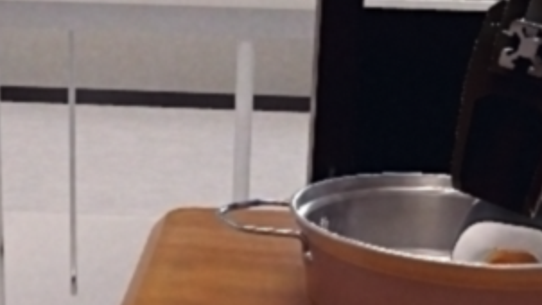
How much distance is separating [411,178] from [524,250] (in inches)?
2.99

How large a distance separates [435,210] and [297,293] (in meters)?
0.066

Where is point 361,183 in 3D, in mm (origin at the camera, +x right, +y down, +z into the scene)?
(32, 11, 290)

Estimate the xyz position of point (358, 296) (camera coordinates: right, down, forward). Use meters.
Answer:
(0.023, 0.039, 0.220)

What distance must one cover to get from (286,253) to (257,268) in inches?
0.80

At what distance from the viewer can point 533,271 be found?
0.659 feet

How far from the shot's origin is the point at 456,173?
212mm

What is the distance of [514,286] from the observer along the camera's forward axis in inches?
8.02

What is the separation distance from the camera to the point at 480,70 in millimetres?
201

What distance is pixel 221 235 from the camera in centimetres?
31.8

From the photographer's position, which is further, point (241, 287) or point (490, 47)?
point (241, 287)

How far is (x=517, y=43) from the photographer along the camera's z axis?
0.631 ft

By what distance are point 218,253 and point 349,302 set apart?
0.084 m

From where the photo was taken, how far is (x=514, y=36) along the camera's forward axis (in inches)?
7.57

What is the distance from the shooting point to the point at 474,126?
0.211 meters
